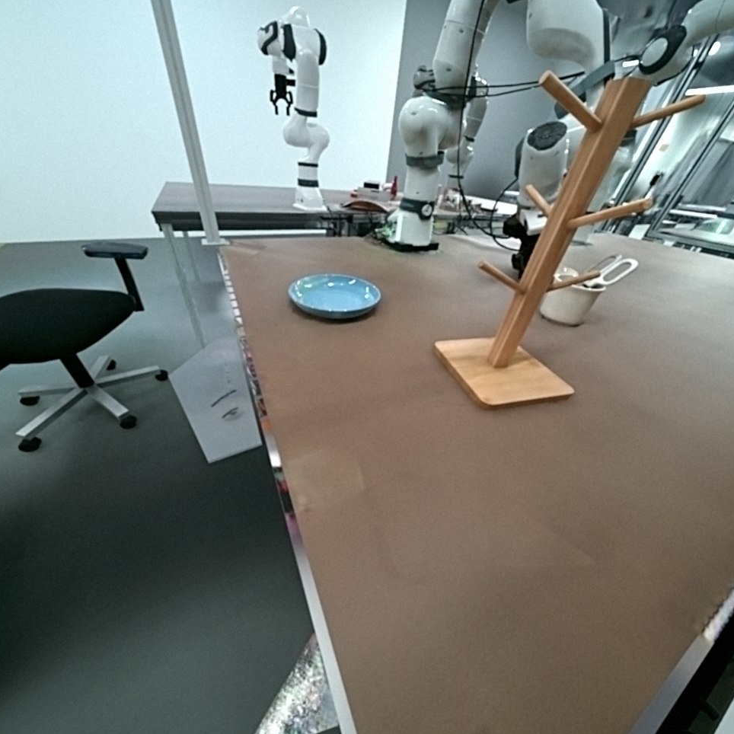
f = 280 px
<question>How far off is the office chair at x=26, y=341 from whoever took this picture in inches? Round it. Reply in plain English.</question>
<answer>The estimated depth of the office chair at x=26, y=341 from the camera is 33 inches.</answer>
<question>Which one is closer up, pixel x=680, y=604 or the blue plate at x=323, y=303? Reply in plain English.</question>
<answer>In this photo, of pixel x=680, y=604 and the blue plate at x=323, y=303, the one closer to the camera is pixel x=680, y=604.</answer>
<question>Is the distance from the camera to pixel x=630, y=109 smaller than the distance from the camera to the white-handled scissors at x=619, y=263? (yes/no)</question>
<answer>yes</answer>
<question>Work out how far the wooden mug rack at x=500, y=381 is from the camera's viewpoint. [inches] Round it. Reply in plain English.</question>
<answer>Measured from the camera, the wooden mug rack at x=500, y=381 is 17 inches away.</answer>
<question>Say the depth of pixel x=83, y=306. [inches] Round it. Reply in plain English.</question>
<answer>The picture puts pixel x=83, y=306 at a depth of 41 inches.</answer>
<question>Compute the depth difference, pixel x=18, y=448 minus pixel x=397, y=543. [inches] Round it. Reply in plain English.</question>
<answer>From the viewpoint, pixel x=18, y=448 is farther than pixel x=397, y=543 by approximately 30 inches.</answer>
